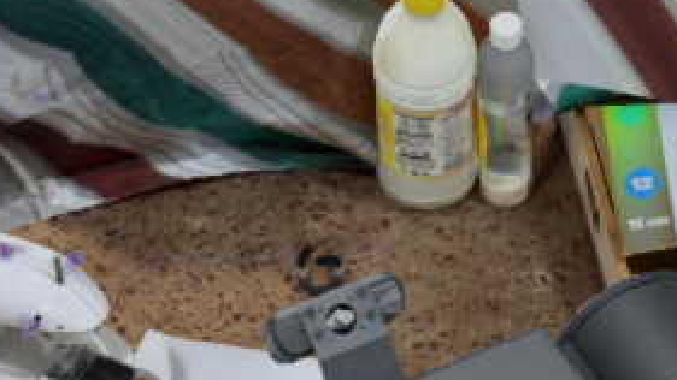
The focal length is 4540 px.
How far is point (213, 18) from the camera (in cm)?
380.0
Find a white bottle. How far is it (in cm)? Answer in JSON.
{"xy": [439, 58], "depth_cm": 374.3}
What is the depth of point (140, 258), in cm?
389.6
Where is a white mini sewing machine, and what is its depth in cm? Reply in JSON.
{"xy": [3, 345], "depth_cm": 378.7}
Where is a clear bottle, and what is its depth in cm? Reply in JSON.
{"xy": [497, 116], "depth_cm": 379.1}
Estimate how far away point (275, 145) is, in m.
3.938
